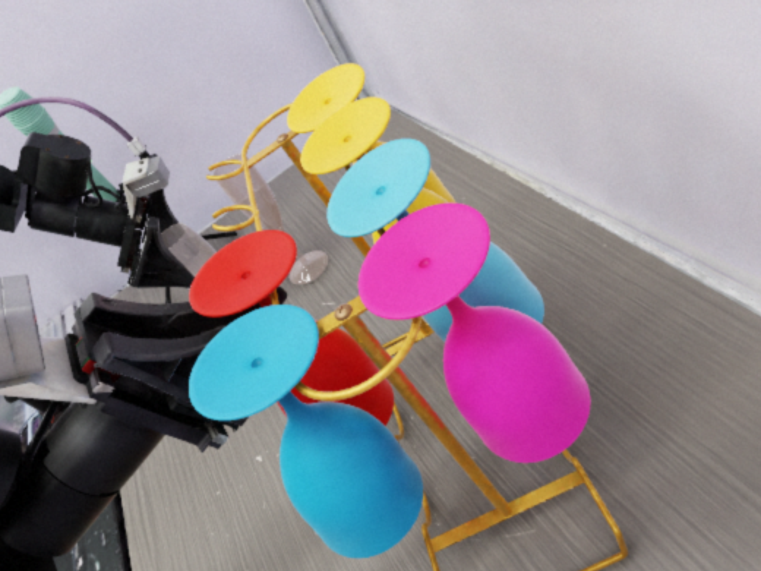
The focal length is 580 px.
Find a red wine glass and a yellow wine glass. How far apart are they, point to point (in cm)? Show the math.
Red wine glass: pixel (250, 264), depth ≈ 37.6 cm
Yellow wine glass: pixel (319, 98), depth ≈ 47.9 cm
Difference across the image ≈ 14.5 cm
Depth difference = 47.9 - 37.6 = 10.3 cm
Total distance = sqrt(difference across the image^2 + depth difference^2) = sqrt(14.5^2 + 10.3^2) = 17.8 cm
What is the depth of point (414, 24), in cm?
86.3
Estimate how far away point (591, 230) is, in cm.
72.5
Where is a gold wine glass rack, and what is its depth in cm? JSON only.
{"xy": [381, 357], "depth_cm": 33.2}
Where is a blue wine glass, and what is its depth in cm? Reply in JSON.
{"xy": [239, 379], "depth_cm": 30.3}
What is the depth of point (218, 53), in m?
1.093
